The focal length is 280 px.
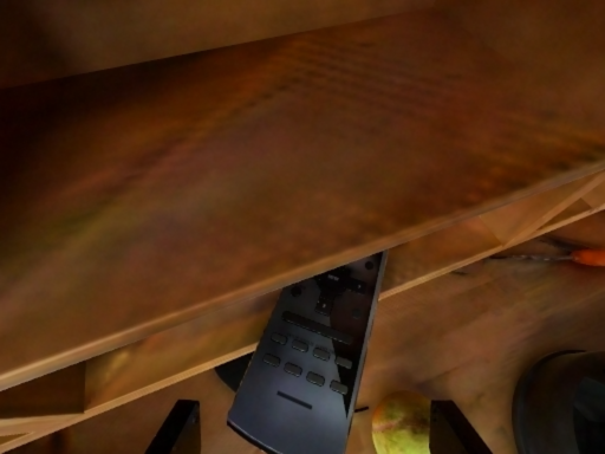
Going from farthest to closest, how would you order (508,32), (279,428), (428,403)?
(428,403)
(508,32)
(279,428)

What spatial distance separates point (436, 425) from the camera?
0.10m

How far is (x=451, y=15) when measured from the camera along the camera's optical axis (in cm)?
16.6

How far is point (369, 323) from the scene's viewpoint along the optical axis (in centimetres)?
13.3

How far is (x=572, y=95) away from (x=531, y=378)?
274 mm

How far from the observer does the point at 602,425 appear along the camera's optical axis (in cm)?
23.5

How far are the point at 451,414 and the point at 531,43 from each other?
0.17m

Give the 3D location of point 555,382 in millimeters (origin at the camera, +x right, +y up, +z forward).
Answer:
(220, -135, 240)

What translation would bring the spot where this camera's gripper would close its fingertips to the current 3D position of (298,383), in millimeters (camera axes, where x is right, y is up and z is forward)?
(-6, 5, 2)

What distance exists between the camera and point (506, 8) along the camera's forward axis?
137mm

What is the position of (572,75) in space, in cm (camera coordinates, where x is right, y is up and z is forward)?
(11.8, 6.6, 12.1)

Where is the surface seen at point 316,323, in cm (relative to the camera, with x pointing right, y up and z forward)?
(0.6, -4.6, 13.1)

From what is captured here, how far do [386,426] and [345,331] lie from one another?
147 mm

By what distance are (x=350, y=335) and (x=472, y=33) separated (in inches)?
7.06

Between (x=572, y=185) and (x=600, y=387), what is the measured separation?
0.21 m

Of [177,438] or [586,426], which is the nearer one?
[177,438]

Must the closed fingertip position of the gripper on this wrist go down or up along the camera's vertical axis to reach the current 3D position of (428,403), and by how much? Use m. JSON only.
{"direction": "down", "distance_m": 0.073}

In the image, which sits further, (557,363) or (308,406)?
(557,363)

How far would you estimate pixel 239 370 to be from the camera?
10.30 inches

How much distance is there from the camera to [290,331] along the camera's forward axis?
5.12 inches

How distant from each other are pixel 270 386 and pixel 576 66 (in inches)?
7.44

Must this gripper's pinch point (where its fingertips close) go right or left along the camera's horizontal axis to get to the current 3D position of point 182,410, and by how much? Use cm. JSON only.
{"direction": "left", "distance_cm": 4.6}

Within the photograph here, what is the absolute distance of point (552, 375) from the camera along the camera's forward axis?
24.9cm

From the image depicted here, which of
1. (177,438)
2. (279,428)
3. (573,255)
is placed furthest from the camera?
(573,255)

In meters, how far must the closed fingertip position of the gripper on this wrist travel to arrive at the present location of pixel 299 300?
0.04

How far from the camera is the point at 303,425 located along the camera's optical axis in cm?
11.0

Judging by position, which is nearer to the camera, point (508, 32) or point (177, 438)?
point (177, 438)
